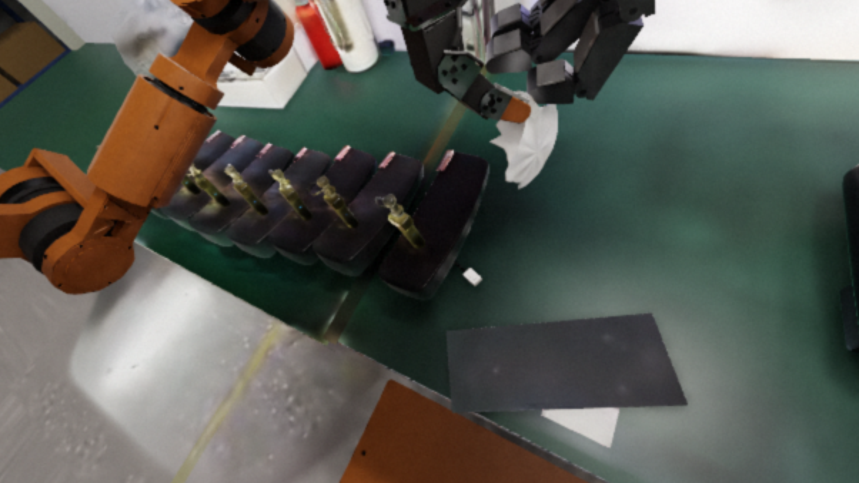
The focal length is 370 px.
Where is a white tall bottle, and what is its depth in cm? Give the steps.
Pixel: (348, 30)
Edges: (328, 34), (369, 19)
Size in pixels = sqrt((369 - 328)^2 + (34 - 19)^2) = 44 px
True size ≈ 8.1 cm
Depth = focal length * true size / size in pixels = 370 * 8.1 / 44 = 68.1 cm
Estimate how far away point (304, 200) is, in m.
0.493
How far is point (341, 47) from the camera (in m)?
0.692
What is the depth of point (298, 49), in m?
0.750
